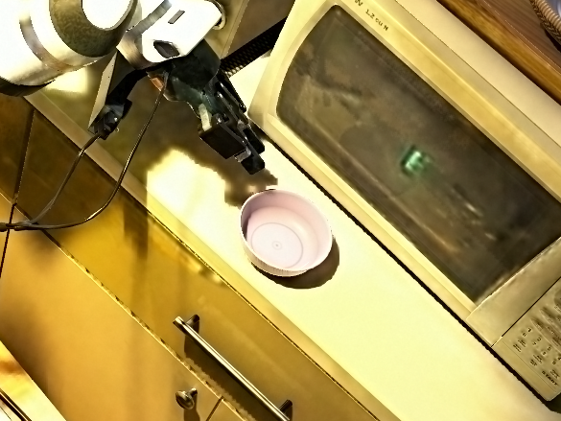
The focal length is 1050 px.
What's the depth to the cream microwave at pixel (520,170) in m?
Roughly 1.10 meters from the viewpoint.
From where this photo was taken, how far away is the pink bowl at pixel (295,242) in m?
Depth: 1.29 meters.
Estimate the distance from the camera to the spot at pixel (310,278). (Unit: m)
The camera is 1.27 meters from the spot at pixel (310,278).
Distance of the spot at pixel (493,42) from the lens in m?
Maybe 1.13 meters.
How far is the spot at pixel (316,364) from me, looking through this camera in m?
1.25 meters from the camera.
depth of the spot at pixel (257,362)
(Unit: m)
That's 1.33 meters.
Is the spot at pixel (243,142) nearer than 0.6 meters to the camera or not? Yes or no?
no
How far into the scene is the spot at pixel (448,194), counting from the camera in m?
1.18 meters, roughly.
